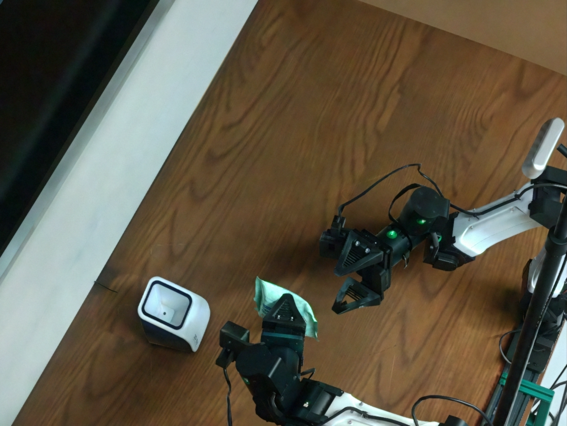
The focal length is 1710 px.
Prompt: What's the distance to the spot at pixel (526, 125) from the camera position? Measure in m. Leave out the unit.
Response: 3.27

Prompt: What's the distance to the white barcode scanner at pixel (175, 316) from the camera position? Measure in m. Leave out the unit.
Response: 3.01

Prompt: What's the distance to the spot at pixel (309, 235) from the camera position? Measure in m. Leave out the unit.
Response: 3.14

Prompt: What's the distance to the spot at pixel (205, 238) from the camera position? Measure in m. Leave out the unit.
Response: 3.14

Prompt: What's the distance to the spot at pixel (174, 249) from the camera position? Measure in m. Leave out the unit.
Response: 3.13

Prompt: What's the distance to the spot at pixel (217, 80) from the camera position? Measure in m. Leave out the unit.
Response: 3.33

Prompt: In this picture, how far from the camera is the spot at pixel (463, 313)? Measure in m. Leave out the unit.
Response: 3.06

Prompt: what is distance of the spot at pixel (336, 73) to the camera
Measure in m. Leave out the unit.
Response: 3.34

